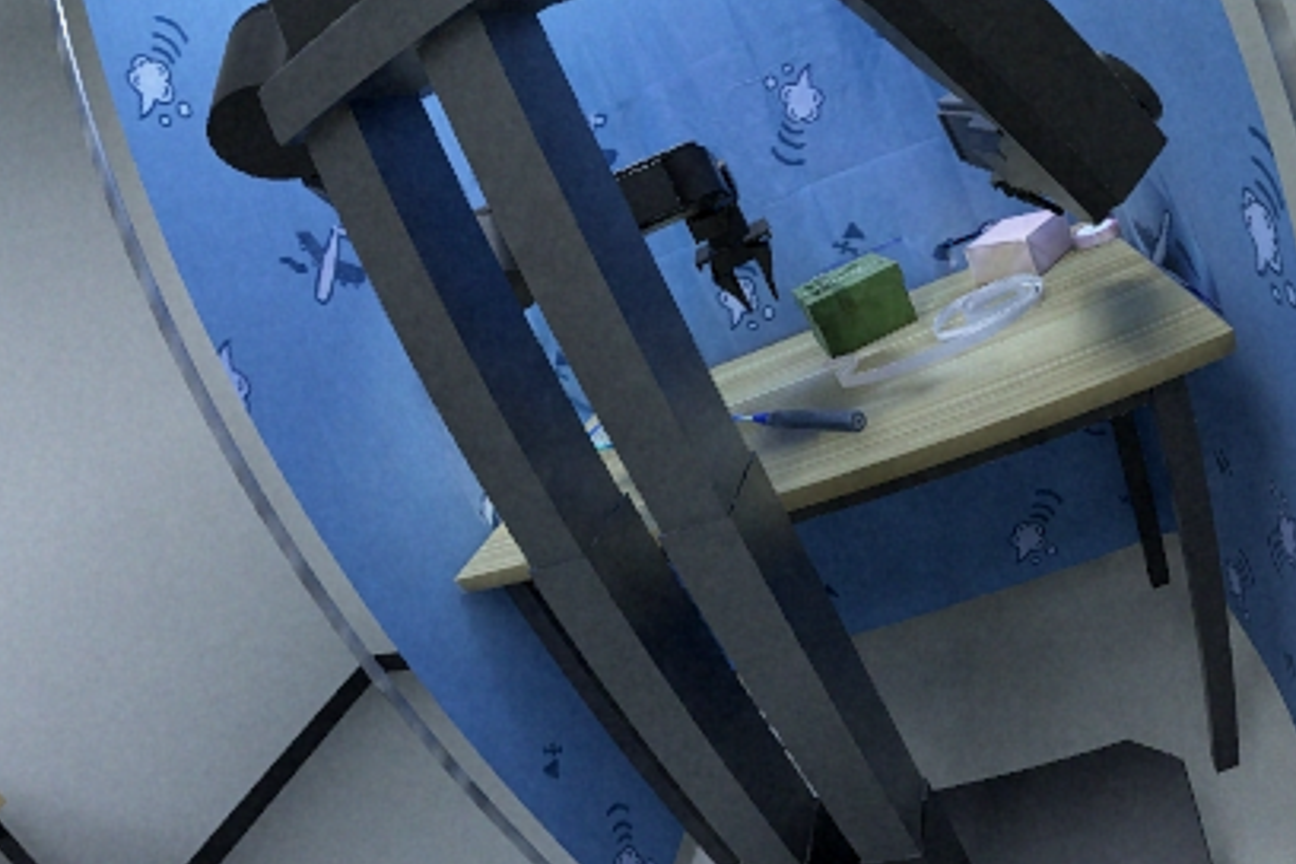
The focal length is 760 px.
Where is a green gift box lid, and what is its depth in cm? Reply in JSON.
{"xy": [840, 290], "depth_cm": 111.2}
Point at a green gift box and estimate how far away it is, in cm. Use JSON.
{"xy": [852, 335], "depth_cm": 113.0}
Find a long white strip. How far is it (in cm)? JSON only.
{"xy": [983, 319], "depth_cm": 99.6}
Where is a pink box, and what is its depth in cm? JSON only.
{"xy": [999, 255], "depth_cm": 108.8}
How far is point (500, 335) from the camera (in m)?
0.428
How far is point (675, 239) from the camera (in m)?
1.380
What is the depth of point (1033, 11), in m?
0.444
